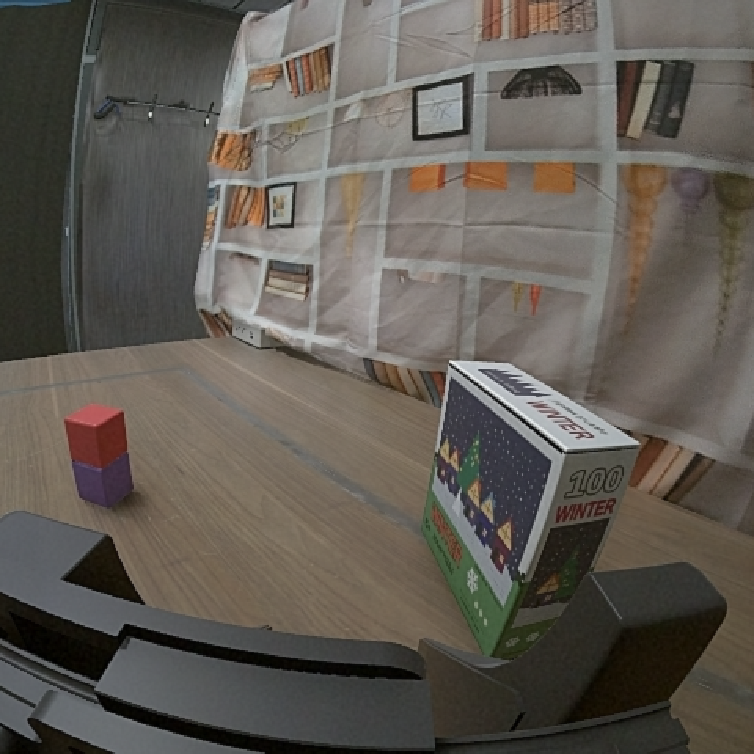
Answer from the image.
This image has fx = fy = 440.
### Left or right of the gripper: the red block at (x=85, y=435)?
left

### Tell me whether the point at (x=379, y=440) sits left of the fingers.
no

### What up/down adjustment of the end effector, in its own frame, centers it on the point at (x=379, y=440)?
89mm down

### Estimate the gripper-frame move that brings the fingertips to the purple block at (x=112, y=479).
221mm left; 49mm down; 188mm forward

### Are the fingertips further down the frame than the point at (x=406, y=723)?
no

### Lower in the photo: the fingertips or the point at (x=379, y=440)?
the fingertips

